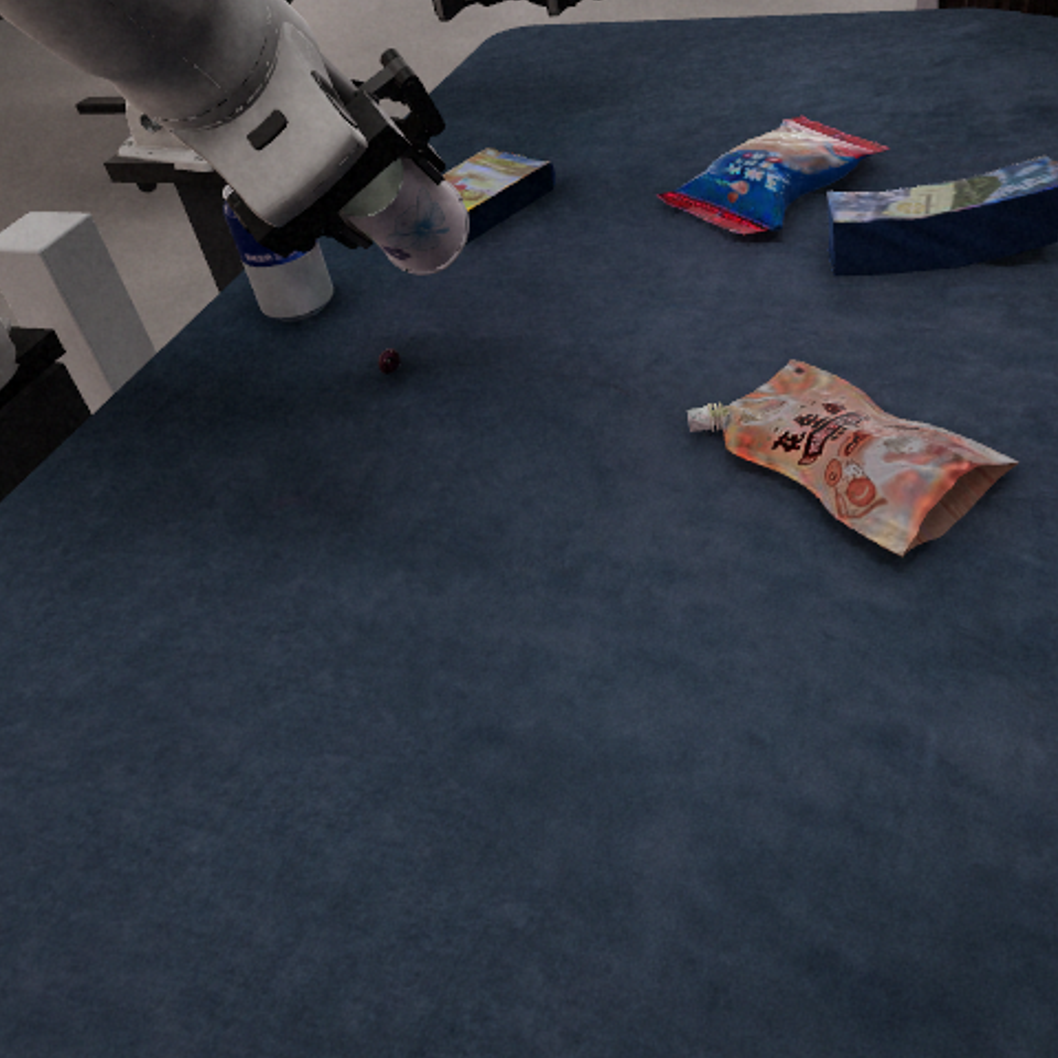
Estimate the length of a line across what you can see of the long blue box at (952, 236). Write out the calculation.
True size ≈ 6.9 cm
Edge pixels: (943, 183), (958, 268)
Size in the image = √((958 - 943)² + (268 - 183)²) = 86 px
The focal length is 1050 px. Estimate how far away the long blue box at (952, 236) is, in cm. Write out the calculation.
Distance = focal length × true size / size in the image = 1050 × 6.9 / 86 = 84.2 cm
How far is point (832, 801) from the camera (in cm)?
49.1
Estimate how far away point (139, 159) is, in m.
1.196
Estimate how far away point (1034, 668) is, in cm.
53.3
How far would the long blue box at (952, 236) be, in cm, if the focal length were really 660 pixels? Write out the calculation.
Distance = focal length × true size / size in the image = 660 × 6.9 / 86 = 53.0 cm
